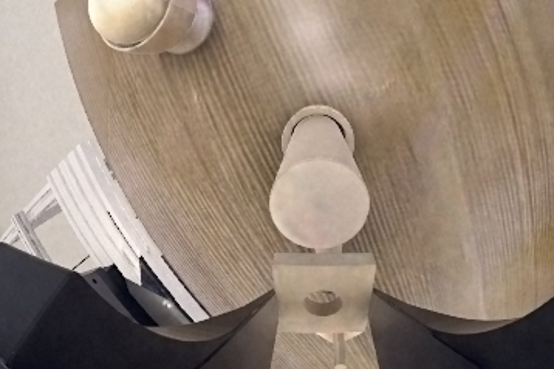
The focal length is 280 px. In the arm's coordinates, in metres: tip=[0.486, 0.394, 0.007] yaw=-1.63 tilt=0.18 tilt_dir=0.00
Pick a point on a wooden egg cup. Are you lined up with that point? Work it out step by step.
Wooden egg cup: at (186, 17)
Spot straight below the gripper: (321, 288)
Gap right in the picture ≈ -0.064 m
Gap up in the picture ≈ 0.127 m
Picture right, in the arm's axes = (cos(yaw), sin(yaw)) = (cos(-1.63), sin(-1.63)) = (-0.059, -0.998)
Picture up, in the arm's axes = (-sin(yaw), cos(yaw)) = (0.998, -0.059)
Move = gap right · picture right + gap up · picture up = -0.064 · (-0.059, -0.998) + 0.127 · (0.998, -0.059) = (0.131, 0.056) m
Goal = tip + move = (0.486, 0.394) + (0.131, 0.056) = (0.617, 0.450) m
Distance to move = √(0.131² + 0.056²) = 0.142 m
Lined up (within 0.02 m)? 0.142 ≥ 0.02, so no
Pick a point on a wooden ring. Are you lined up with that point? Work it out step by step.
Wooden ring: at (321, 110)
Spot straight below the gripper: (321, 288)
Gap right in the picture ≈ -0.001 m
Gap up in the picture ≈ 0.079 m
Picture right, in the arm's axes = (cos(yaw), sin(yaw)) = (cos(-1.63), sin(-1.63)) = (-0.059, -0.998)
Picture up, in the arm's axes = (-sin(yaw), cos(yaw)) = (0.998, -0.059)
Move = gap right · picture right + gap up · picture up = -0.001 · (-0.059, -0.998) + 0.079 · (0.998, -0.059) = (0.079, -0.004) m
Goal = tip + move = (0.486, 0.394) + (0.079, -0.004) = (0.565, 0.390) m
Distance to move = √(0.079² + (-0.004)²) = 0.079 m
Lined up (within 0.02 m)? 0.079 ≥ 0.02, so no
